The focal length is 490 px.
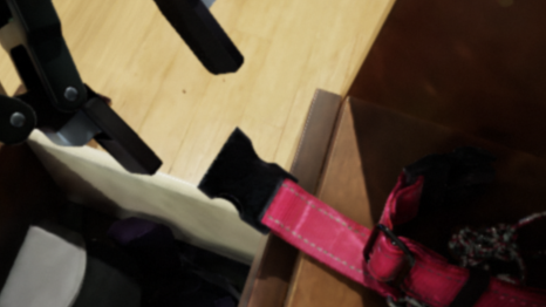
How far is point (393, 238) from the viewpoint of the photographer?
197 mm

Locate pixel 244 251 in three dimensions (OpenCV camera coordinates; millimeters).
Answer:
(-29, 97, 488)

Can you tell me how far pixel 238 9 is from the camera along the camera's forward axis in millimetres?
1710

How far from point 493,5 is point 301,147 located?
11.2cm

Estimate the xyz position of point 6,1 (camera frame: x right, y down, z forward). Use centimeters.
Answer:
(-8.5, -4.8, 15.1)

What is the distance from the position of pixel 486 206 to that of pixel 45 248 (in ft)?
1.188

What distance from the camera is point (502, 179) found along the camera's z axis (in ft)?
0.850

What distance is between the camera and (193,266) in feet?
1.602

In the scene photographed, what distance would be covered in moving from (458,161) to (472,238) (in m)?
0.038

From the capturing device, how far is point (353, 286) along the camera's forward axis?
224 mm

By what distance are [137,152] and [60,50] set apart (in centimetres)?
4.5

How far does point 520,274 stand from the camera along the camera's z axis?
231 millimetres

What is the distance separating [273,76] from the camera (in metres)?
1.609

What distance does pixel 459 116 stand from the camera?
0.258 meters

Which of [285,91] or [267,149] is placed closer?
[267,149]

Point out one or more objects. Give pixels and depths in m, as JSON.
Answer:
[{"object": "pink collar", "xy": [443, 286], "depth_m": 0.200}]

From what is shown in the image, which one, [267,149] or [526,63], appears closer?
[526,63]

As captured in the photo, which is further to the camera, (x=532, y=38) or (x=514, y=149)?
(x=514, y=149)
